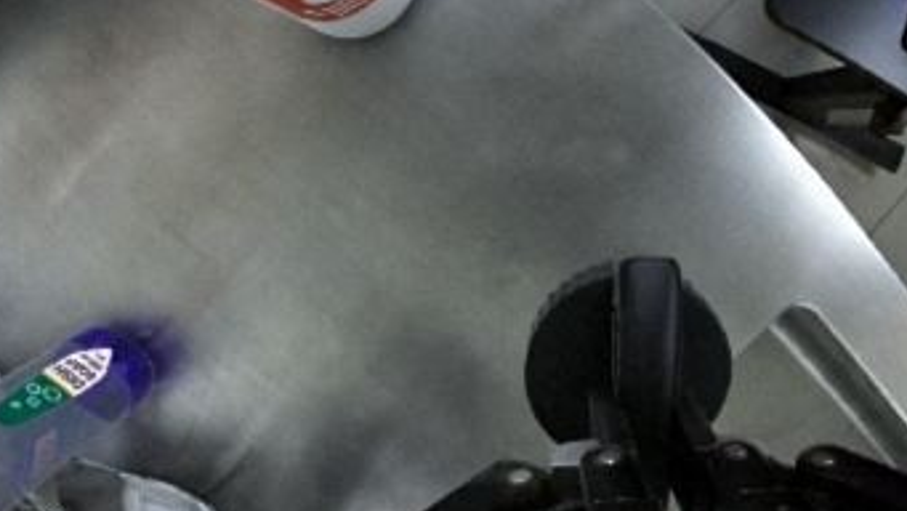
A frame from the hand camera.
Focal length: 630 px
Along the approach vector, what's the offset from the TCP to the dish soap bottle at [25, 424], in m? A rough figure will do.
Answer:
approximately 0.12 m
If the gripper were to line up with the dish soap bottle at [25, 424], would it shift left or right?
Answer:
left
Based on the wrist camera, what up or down move of the end effector aligns it with the dish soap bottle at [25, 424], in m? A rough figure will do.
Answer:
0.08 m down
